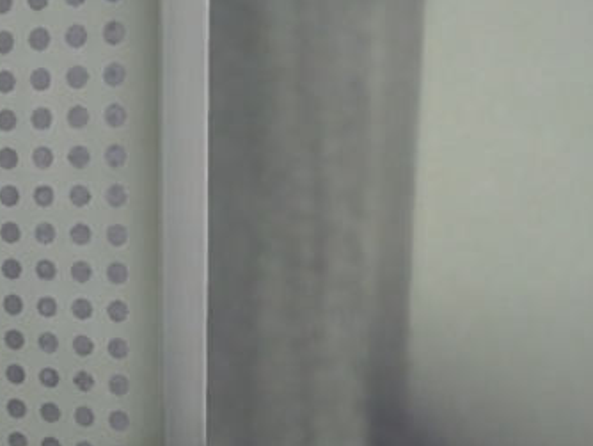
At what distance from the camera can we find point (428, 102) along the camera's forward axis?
0.436ft

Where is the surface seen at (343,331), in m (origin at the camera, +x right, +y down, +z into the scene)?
(0.010, 0.025, 0.178)

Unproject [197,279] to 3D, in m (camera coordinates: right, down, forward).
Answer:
(-0.019, 0.010, 0.131)

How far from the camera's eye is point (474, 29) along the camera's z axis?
11.8 centimetres

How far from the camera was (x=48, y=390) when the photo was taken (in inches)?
5.95

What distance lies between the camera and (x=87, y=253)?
142mm

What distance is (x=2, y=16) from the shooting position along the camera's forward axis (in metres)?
0.129

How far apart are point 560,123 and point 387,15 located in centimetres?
5.2

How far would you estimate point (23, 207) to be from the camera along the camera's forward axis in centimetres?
14.0

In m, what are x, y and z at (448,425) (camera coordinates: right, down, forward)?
(0.026, 0.036, 0.139)

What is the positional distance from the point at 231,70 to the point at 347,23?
0.095 m

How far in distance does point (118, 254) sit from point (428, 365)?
0.211 ft

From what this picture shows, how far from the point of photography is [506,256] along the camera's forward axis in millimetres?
118

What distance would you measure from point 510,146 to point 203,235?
0.055 m

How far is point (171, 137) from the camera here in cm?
12.2

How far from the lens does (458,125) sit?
125 millimetres

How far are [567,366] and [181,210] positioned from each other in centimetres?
6.5
